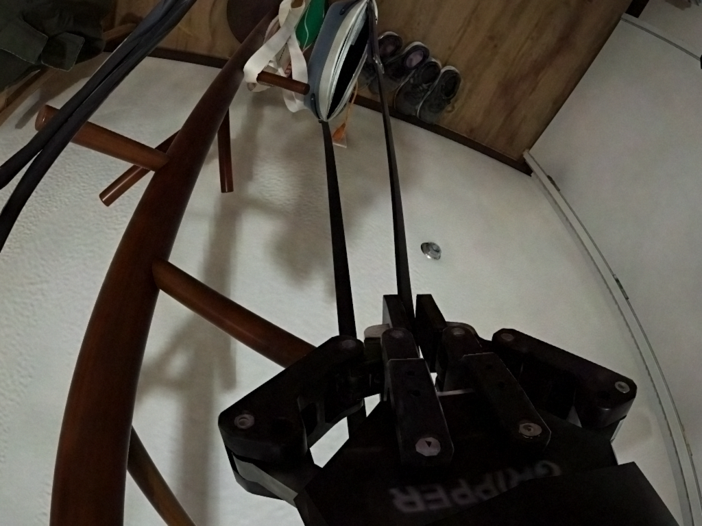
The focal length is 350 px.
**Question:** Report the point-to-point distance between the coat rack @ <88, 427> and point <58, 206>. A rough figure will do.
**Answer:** That's roughly 63 centimeters.

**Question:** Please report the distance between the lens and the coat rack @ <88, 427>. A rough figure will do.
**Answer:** I'd say 12 centimeters.

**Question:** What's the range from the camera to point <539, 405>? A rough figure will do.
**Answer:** That's 11 centimeters.

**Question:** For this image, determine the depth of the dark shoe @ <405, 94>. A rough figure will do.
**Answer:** Depth: 134 centimeters.

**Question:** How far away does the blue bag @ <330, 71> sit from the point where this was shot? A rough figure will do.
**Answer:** Around 46 centimeters.

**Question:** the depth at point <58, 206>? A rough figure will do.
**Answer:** 51 centimeters, roughly.

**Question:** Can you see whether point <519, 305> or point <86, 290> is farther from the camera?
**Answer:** Point <519, 305> is further away.

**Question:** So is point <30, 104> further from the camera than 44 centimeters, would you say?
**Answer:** Yes

